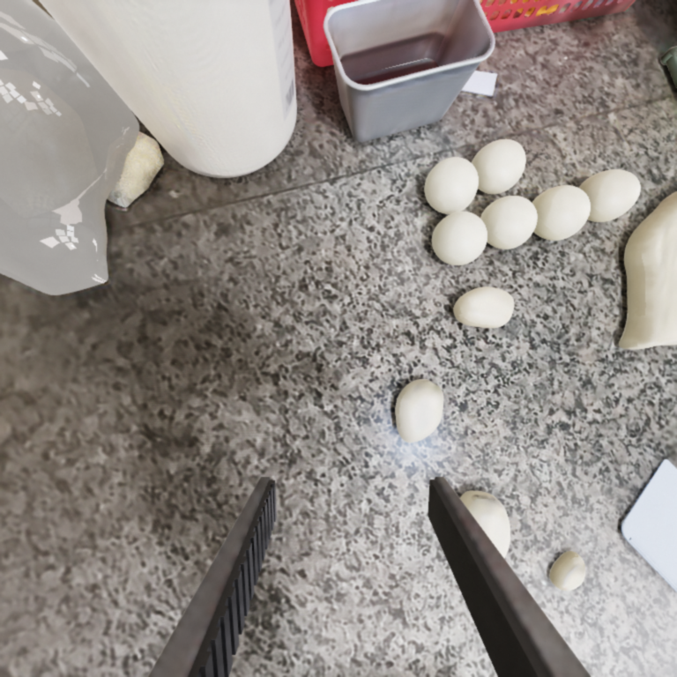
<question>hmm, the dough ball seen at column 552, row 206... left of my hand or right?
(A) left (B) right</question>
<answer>B</answer>
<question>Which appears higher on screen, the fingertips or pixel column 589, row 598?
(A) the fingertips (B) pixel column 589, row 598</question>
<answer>A</answer>
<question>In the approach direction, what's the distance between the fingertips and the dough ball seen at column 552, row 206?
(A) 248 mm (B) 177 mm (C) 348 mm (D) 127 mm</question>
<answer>D</answer>
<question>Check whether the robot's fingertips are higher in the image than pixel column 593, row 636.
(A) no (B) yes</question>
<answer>B</answer>
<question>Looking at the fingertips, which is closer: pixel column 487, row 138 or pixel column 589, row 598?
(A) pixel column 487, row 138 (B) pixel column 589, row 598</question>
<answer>B</answer>
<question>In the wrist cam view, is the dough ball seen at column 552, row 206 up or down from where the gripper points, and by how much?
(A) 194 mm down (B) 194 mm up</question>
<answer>B</answer>
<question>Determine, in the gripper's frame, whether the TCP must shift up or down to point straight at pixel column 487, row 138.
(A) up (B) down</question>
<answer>A</answer>
